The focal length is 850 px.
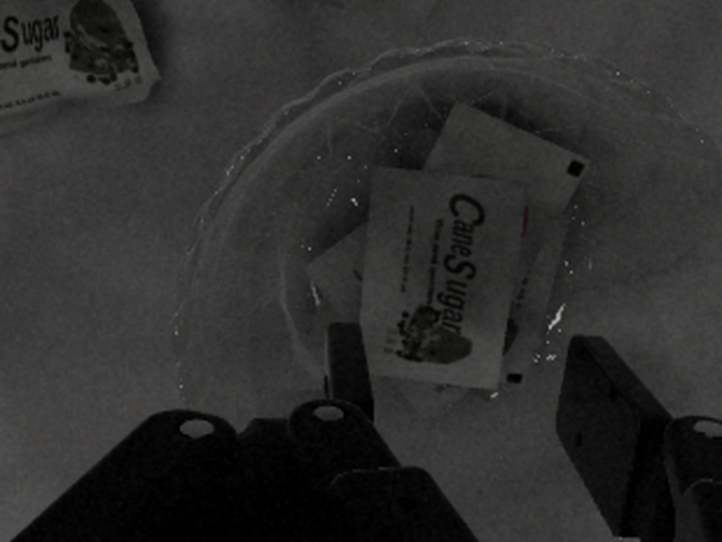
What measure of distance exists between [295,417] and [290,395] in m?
0.017

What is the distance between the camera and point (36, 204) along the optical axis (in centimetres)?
21.9

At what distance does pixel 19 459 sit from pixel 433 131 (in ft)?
0.495

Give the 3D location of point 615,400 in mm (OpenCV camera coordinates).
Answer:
(42, 22, 145)

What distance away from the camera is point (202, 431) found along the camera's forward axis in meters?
0.114

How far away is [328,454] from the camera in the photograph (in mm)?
111

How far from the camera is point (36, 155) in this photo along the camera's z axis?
0.216 m

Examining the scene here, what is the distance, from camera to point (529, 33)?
0.215 meters

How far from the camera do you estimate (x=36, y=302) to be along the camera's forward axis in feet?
0.747

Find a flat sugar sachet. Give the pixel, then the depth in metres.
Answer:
(487, 157), 0.203 metres

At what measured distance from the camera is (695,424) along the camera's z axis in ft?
0.423

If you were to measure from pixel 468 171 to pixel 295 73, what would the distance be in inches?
1.97

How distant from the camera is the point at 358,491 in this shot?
0.315 ft

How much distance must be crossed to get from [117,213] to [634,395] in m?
0.140

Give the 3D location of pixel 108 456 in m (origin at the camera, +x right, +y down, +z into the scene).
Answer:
(-0.032, 0.024, 0.106)
